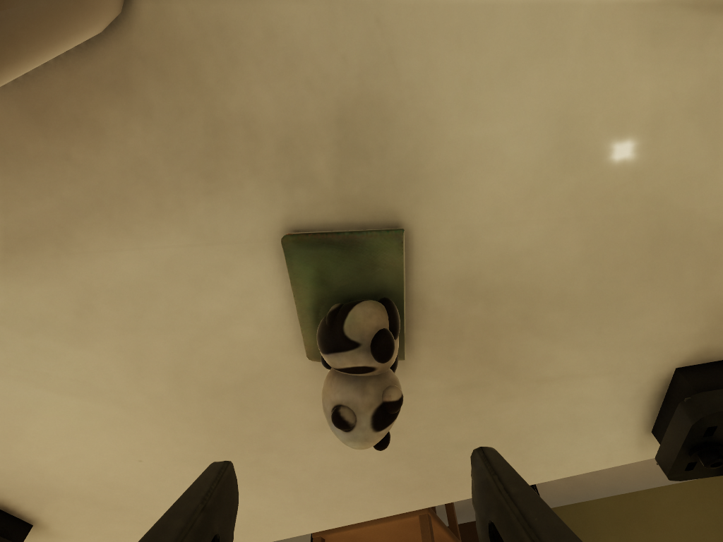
Question: Tell me how much farther the gripper must advance to line up with the black white panda figurine.
(1) 4.2 centimeters (2) 8.0 centimeters (3) 29.4 centimeters (4) 15.3 centimeters
Answer: 1

Question: Tell me how much farther the gripper must advance to line up with pixel column 534, row 94.
(1) 5.5 centimeters (2) 8.2 centimeters
Answer: 1

Question: Tell me how much farther the gripper must advance to line up with pixel column 16, row 153.
(1) 6.0 centimeters (2) 27.1 centimeters (3) 57.8 centimeters (4) 12.7 centimeters
Answer: 1

Question: Tell me how much farther the gripper must advance to line up with pixel column 345, row 147.
(1) 20.4 centimeters (2) 8.9 centimeters (3) 13.4 centimeters (4) 5.9 centimeters
Answer: 4

